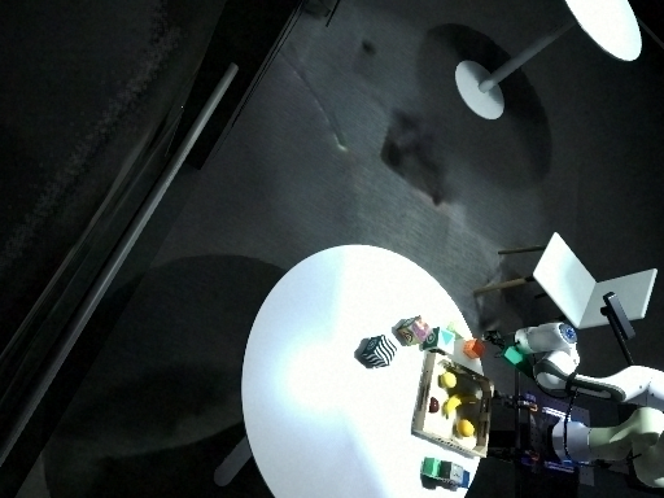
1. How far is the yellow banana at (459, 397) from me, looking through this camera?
around 5.5 feet
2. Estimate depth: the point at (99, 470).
around 5.7 feet
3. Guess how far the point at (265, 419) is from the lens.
around 4.5 feet
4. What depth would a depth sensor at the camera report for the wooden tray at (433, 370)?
around 5.4 feet
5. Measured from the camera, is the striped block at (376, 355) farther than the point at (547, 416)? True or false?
false
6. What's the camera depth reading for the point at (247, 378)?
around 4.5 feet
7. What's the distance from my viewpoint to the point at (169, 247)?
around 6.9 feet
